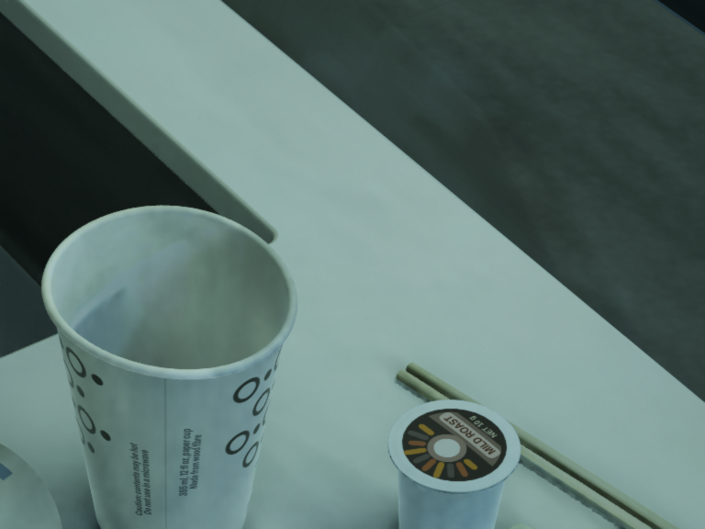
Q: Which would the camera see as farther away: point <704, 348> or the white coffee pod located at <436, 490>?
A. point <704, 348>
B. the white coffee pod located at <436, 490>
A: A
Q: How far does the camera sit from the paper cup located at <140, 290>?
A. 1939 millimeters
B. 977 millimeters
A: B
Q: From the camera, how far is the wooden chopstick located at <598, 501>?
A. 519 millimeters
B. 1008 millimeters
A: B
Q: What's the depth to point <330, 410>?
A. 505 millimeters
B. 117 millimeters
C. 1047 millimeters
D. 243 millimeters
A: C
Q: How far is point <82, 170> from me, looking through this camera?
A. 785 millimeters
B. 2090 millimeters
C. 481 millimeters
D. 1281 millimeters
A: D
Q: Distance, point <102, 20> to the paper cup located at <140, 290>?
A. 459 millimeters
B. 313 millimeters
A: B
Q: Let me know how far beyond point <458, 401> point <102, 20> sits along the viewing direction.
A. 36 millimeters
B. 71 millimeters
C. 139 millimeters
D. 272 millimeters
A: D
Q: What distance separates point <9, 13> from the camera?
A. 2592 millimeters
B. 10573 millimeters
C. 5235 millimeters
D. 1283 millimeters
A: D
